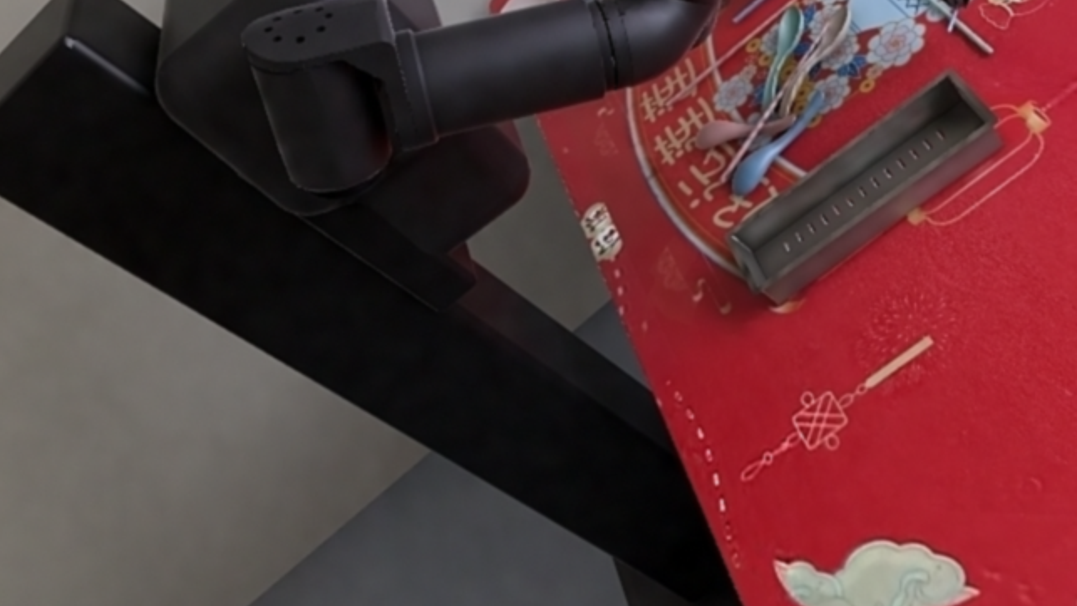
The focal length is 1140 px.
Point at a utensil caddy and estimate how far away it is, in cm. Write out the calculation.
Pixel: (764, 260)
Edge pixels: (745, 276), (983, 102)
Size in the image = √((983 - 745)² + (276 - 102)²) = 295 px
True size ≈ 28.9 cm
Distance = focal length × true size / size in the image = 1140 × 28.9 / 295 = 111.7 cm
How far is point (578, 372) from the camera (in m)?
1.412
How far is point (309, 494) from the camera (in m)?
2.587
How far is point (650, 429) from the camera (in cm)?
147.8
